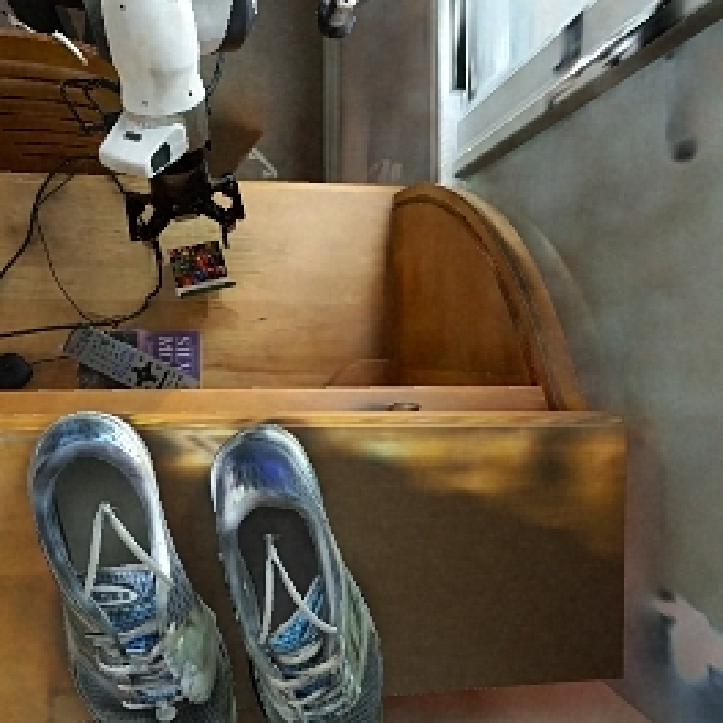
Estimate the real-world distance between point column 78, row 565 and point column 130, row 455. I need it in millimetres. 124 millimeters
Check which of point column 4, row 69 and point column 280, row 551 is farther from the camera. point column 4, row 69
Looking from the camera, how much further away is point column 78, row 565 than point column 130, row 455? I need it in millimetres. 54 millimeters
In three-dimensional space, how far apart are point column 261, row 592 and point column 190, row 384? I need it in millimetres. 375 millimeters
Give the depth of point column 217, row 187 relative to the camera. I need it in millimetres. 638 millimeters
